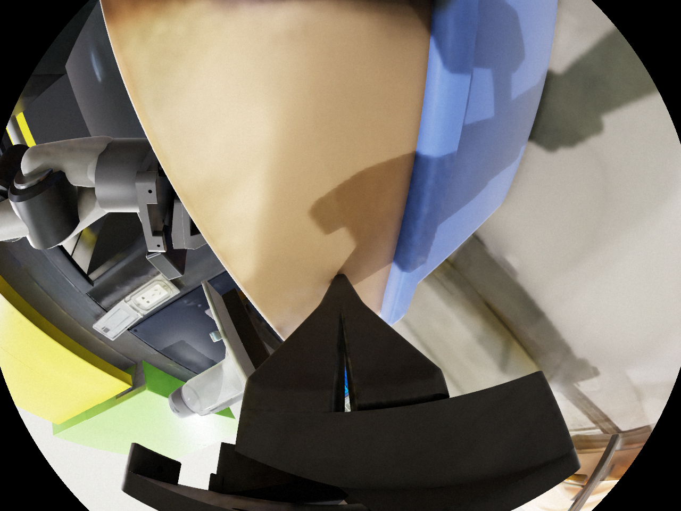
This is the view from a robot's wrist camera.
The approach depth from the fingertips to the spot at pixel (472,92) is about three centimetres.
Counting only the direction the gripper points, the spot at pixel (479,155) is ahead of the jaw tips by six centimetres.
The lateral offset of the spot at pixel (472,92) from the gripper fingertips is seven centimetres right.
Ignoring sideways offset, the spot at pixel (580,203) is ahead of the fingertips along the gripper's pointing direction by nine centimetres.
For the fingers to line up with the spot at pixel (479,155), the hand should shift ten centimetres right.
